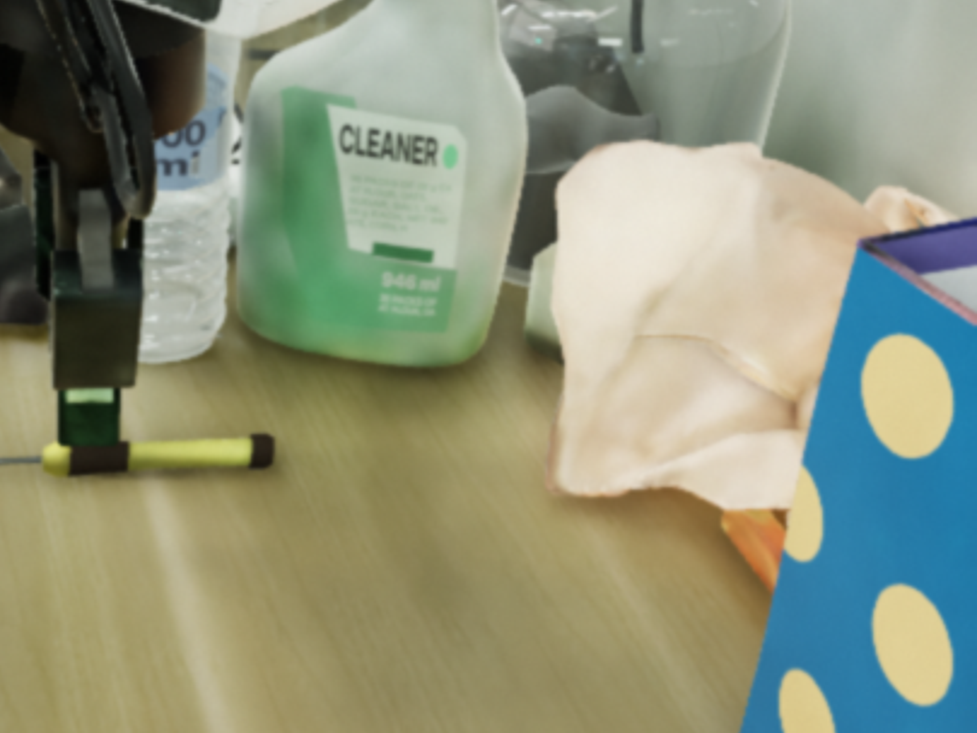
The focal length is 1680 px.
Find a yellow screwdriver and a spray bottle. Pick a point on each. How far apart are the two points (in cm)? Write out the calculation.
Yellow screwdriver: pixel (95, 456), depth ≈ 64.3 cm
Spray bottle: pixel (336, 126), depth ≈ 66.7 cm
Offset in the image plane ≈ 15.9 cm
Depth offset = 66.7 − 64.3 = 2.4 cm
Straight-line distance = √(offset in the image plane² + depth offset²) = √(15.9² + 2.4²) = 16.1 cm
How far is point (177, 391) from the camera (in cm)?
69.8
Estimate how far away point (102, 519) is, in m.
0.627
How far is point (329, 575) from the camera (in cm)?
61.3
